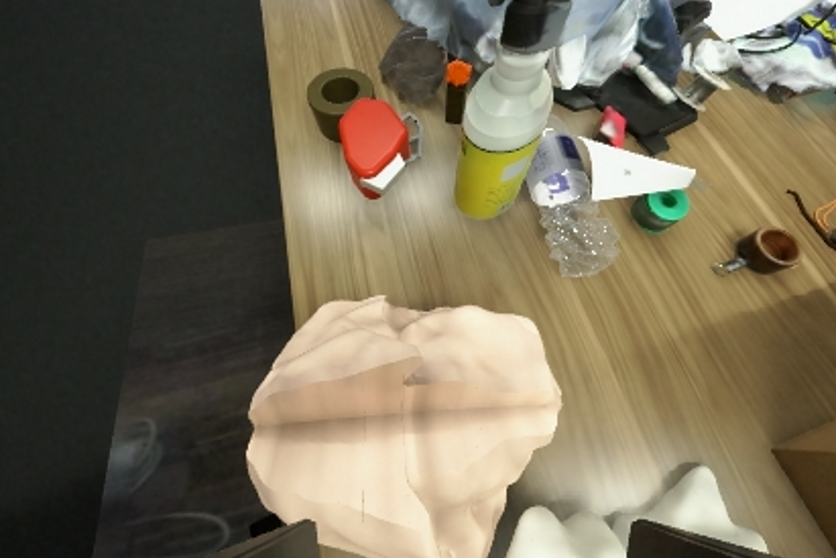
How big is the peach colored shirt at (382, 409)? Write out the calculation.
True size ~ 17.9 cm
Edges: (278, 356), (516, 478)
Apparent size = sqrt((516 - 278)**2 + (478 - 356)**2) = 267 px
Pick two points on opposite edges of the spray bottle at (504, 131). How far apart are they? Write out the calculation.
True size ~ 6.9 cm
Edges: (461, 117), (538, 143)
Apparent size = sqrt((538 - 461)**2 + (143 - 117)**2) = 81 px
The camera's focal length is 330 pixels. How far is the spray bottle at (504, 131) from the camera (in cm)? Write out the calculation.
Depth = focal length * true size / apparent size = 330 * 6.9 / 81 = 28.1 cm
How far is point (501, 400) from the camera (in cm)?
21.8
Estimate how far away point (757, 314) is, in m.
0.343
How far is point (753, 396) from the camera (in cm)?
31.1
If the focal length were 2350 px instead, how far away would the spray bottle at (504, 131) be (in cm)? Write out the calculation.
Depth = focal length * true size / apparent size = 2350 * 6.9 / 81 = 200.2 cm
